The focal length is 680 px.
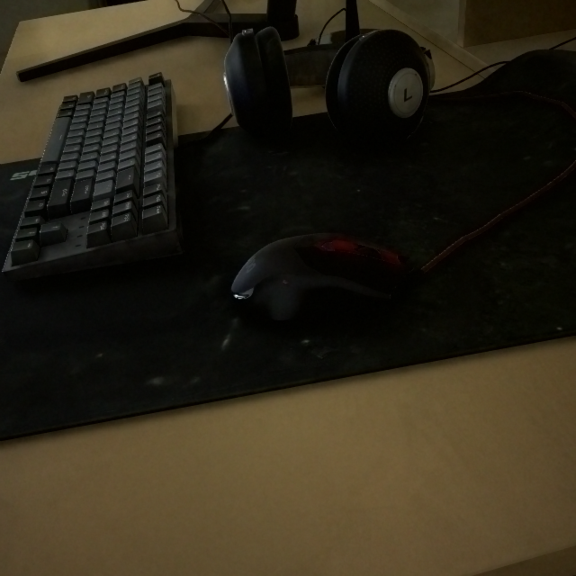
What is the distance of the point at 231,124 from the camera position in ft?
2.421

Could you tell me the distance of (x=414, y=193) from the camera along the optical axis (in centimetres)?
56.8

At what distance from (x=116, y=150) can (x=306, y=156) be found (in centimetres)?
17.7

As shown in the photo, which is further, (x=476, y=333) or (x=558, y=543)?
(x=476, y=333)

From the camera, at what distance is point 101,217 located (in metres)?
0.519

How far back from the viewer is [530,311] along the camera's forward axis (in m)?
0.429

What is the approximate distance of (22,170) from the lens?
69.0cm

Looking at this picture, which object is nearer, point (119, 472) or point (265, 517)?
point (265, 517)

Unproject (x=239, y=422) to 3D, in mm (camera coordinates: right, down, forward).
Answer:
(-27, 76, 384)

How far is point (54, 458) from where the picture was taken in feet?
1.236

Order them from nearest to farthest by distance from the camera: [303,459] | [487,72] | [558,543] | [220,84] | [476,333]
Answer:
1. [558,543]
2. [303,459]
3. [476,333]
4. [487,72]
5. [220,84]

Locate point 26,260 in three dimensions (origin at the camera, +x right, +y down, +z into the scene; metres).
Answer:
(-0.194, -0.020, 0.503)

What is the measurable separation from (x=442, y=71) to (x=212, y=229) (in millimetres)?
404

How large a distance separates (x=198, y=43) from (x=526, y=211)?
646 mm

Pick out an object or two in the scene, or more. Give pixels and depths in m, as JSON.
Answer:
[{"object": "red cable", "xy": [454, 247], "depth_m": 0.478}, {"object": "black headphones", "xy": [357, 97], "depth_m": 0.597}]

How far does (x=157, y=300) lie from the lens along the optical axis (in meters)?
0.482

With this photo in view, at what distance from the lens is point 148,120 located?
668 mm

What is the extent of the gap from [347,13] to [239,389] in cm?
59.8
